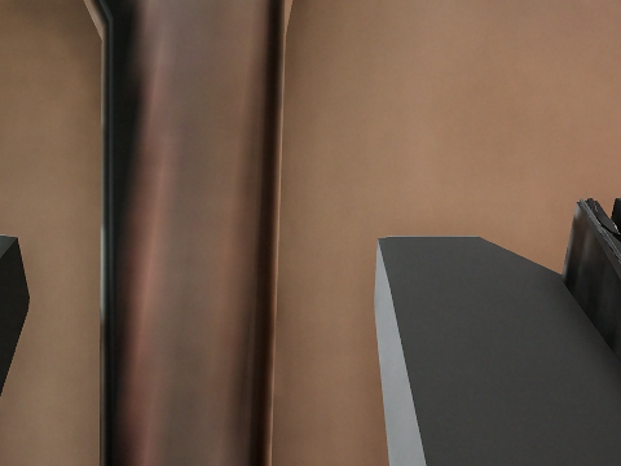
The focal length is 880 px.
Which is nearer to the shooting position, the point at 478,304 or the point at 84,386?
the point at 478,304

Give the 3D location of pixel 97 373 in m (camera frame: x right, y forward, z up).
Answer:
(-0.027, 0.110, -0.018)

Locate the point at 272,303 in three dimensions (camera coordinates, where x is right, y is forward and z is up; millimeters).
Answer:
(-3, 79, -6)

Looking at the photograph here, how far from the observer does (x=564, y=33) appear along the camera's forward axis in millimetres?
132

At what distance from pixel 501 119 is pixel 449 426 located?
0.264 ft

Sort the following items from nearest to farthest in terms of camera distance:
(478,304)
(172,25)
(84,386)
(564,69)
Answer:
(478,304) → (172,25) → (84,386) → (564,69)

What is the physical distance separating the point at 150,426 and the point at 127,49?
3.7cm

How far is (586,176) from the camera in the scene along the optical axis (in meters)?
0.124

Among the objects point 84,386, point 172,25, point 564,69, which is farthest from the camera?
point 564,69

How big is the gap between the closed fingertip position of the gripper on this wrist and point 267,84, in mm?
19

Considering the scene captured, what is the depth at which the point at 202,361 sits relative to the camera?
0.075 metres

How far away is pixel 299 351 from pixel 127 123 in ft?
0.138

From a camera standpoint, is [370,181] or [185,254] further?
[370,181]

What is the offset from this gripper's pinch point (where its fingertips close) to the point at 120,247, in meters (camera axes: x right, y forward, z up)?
(-0.007, -0.003, 0.002)

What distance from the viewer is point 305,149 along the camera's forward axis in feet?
0.402

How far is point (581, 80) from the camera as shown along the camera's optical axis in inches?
5.09

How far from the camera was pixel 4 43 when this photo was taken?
0.125 m

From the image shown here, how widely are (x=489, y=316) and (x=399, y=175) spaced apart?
5.9 centimetres

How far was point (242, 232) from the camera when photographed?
0.079m

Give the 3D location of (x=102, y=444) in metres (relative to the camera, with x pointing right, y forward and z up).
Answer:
(-0.018, 0.074, -0.018)

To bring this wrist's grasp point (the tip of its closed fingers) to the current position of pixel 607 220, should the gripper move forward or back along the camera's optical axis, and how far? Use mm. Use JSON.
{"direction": "back", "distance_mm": 17}

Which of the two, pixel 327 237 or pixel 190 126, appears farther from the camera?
pixel 327 237

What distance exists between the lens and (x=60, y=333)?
0.365ft

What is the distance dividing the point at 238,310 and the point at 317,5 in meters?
0.068

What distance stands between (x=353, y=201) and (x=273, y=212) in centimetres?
4.0

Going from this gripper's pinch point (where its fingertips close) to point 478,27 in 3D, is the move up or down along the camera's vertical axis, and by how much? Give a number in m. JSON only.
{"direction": "up", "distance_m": 0.034}

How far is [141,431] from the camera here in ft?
0.239
